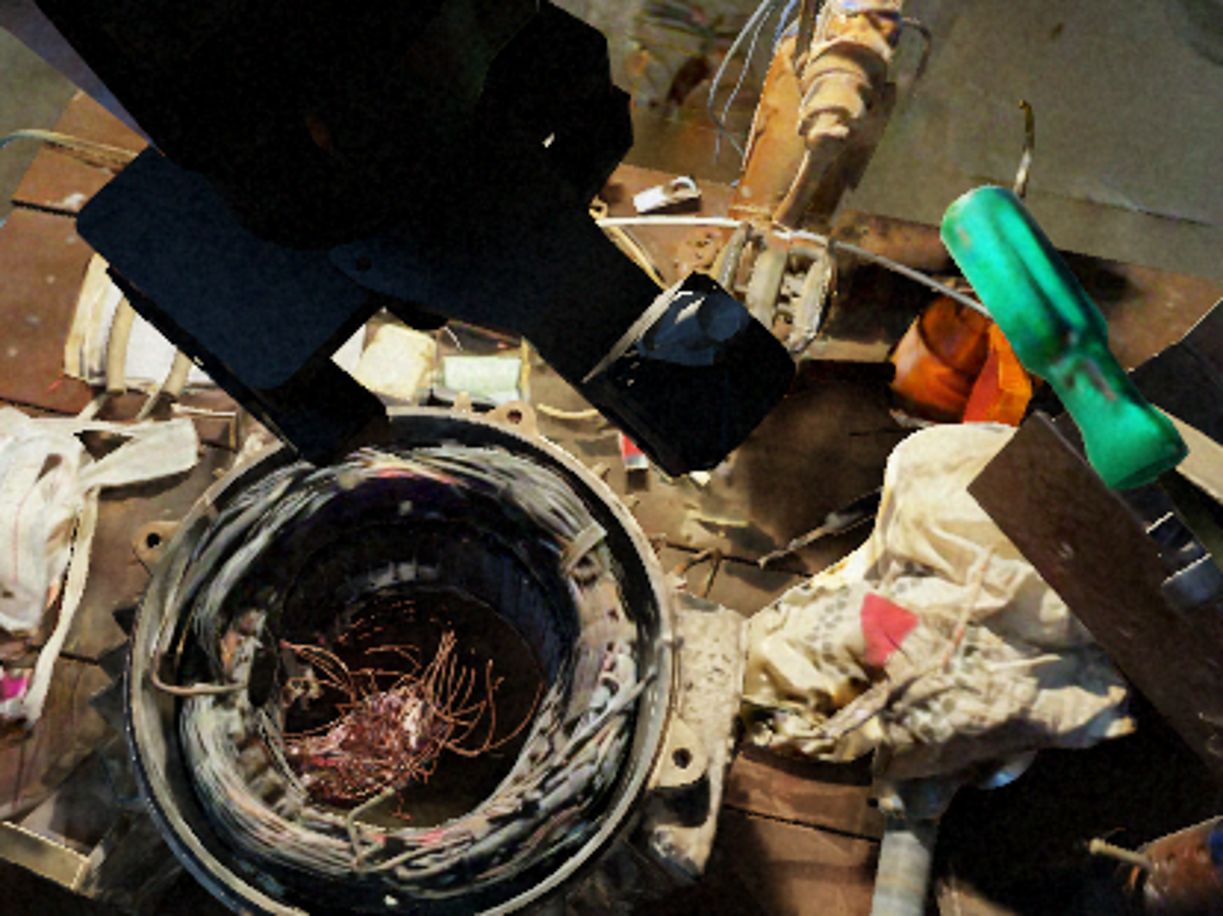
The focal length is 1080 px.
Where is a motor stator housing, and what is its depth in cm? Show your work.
Pixel: (437, 499)
Endpoints: (132, 538), (630, 909)
Size in the image = sqrt((630 - 132)**2 + (909 - 538)**2) = 621 px
Physical size ~ 28.8 cm
Distance from the camera = focal length * physical size / size in the image = 1080 * 28.8 / 621 = 50.1 cm
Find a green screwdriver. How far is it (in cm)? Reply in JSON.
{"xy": [1077, 334], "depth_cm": 32.7}
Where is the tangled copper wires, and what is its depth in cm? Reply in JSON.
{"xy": [399, 726], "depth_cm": 52.2}
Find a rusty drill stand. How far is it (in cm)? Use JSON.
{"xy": [829, 63], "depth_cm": 56.7}
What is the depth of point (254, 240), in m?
0.215
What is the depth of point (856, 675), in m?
0.623
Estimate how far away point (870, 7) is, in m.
0.580
